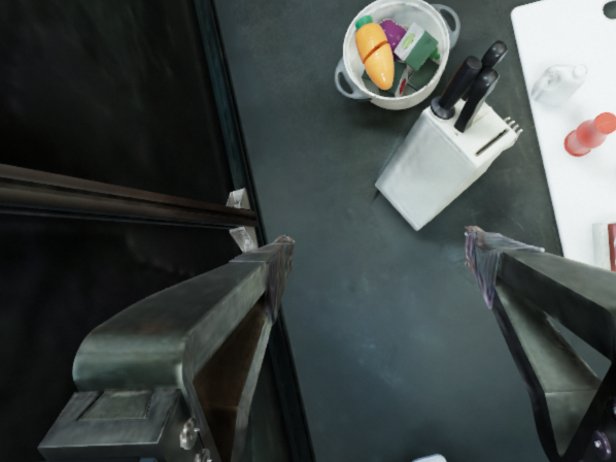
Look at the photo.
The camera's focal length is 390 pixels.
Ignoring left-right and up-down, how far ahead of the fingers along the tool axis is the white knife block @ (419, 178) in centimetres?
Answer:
About 22.5 cm, forward only.
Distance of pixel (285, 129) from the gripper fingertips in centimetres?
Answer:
Approximately 38.6 cm.
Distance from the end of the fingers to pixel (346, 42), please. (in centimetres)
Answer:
35.5 cm.
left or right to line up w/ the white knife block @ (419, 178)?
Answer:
That's right.
